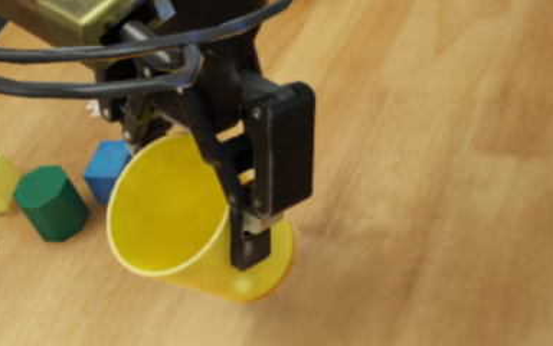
Q: The green octagonal block at (66,212) and the point at (42,43): which is further from the camera?
A: The point at (42,43)
Q: When you look at this picture and think about how far things are from the camera, which would you say is nearer, the point at (320,65) or the point at (156,313)?
A: The point at (156,313)
Q: The point at (336,345) vs the point at (28,206): is the first one nearer the camera? Yes or no?
A: Yes
Q: Camera-to-point at (344,165) range (cm)? Roughly is fine.
A: 64 cm
Q: Find the depth of the point at (367,302). I need it in cm. Roughly is fine.
A: 56 cm
Q: Taking depth into account, what's the distance between the green octagonal block at (66,212) and the point at (320,65) (cm)? Roughly is fine.
A: 21 cm
